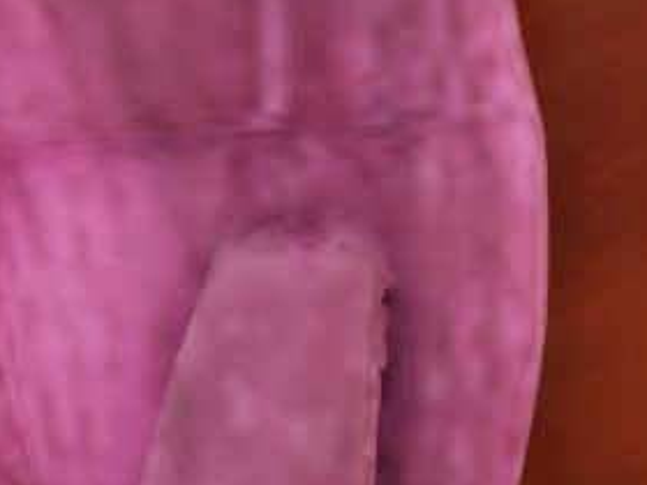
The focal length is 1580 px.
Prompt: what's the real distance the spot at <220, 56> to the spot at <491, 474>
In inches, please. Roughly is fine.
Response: around 1 in

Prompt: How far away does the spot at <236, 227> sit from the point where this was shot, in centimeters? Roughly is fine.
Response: around 8 cm

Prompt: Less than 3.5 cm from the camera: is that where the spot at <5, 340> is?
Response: no

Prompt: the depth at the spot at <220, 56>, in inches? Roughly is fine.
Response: around 3 in

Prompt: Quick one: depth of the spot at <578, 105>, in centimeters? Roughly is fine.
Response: around 13 cm

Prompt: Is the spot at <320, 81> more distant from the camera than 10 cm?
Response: no

